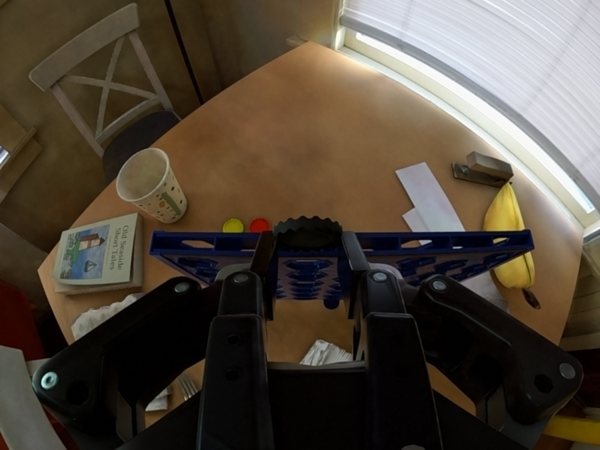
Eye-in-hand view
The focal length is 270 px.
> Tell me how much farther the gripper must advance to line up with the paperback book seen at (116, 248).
21.2 centimetres
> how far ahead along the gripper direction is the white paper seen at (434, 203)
29.6 centimetres
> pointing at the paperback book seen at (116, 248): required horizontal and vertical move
left by 30.1 centimetres; down by 11.3 centimetres
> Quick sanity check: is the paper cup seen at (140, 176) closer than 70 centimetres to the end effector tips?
yes
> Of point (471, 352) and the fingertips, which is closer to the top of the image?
the fingertips
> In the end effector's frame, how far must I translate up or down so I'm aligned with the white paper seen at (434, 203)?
down by 6.5 centimetres
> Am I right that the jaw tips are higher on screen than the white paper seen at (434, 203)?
no
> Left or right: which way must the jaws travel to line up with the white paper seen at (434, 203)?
right
